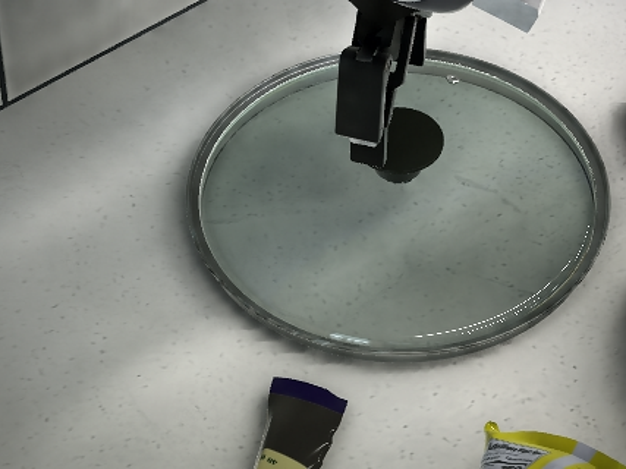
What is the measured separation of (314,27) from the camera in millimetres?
1868

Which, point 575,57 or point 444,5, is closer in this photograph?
point 444,5

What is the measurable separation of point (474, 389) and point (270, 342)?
0.433 ft

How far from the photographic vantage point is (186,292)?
1.700m

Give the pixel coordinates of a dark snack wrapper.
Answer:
(302,427)

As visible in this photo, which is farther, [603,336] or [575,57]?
[575,57]

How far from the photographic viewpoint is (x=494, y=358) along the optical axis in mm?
1660

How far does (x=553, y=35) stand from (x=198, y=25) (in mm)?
249

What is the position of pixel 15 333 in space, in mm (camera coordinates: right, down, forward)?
(-188, 62, 1677)

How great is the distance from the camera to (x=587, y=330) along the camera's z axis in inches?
65.96

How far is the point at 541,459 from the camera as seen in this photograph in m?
1.504

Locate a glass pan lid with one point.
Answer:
[510, 163]

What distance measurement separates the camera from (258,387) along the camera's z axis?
64.79 inches

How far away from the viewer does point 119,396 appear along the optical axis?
5.386 feet

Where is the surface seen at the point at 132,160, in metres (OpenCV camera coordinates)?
(-0.121, -0.050, 1.780)

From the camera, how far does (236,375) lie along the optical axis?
1652 millimetres

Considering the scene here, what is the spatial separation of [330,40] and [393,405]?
330mm

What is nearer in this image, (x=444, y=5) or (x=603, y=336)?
(x=444, y=5)

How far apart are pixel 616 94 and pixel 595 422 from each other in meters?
0.289
